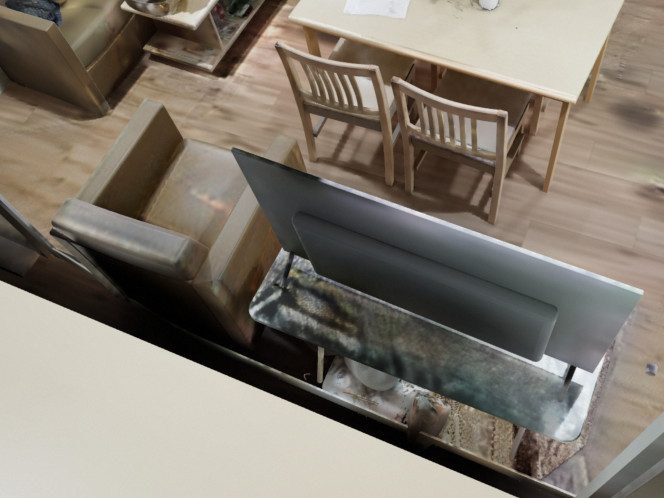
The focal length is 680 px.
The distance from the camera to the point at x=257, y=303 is 7.8 feet.
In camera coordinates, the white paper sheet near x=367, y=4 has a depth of 9.8 feet.
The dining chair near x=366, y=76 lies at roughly 8.9 feet from the camera.
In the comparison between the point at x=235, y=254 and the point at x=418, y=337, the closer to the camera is the point at x=418, y=337.
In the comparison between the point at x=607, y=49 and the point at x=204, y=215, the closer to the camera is the point at x=204, y=215.
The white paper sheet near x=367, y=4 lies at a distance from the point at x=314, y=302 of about 4.7 feet.
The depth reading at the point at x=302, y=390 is 9.7 feet.
